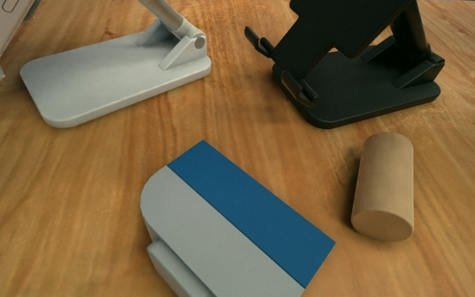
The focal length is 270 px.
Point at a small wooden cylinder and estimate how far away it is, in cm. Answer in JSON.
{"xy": [394, 207], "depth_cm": 11.1}
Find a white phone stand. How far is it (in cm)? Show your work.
Position in the image: (118, 79)
Edge pixels: (29, 92), (197, 28)
Size in the image = √((197 - 29)² + (92 - 28)²) = 180 px
Actual size ≈ 11.0 cm
Distance = focal length · actual size / size in the image = 270 · 11.0 / 180 = 16.5 cm
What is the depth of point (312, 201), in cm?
13.7
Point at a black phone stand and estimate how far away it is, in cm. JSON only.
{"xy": [339, 23], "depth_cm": 14.2}
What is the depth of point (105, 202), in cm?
12.8
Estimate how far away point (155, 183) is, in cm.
9.9
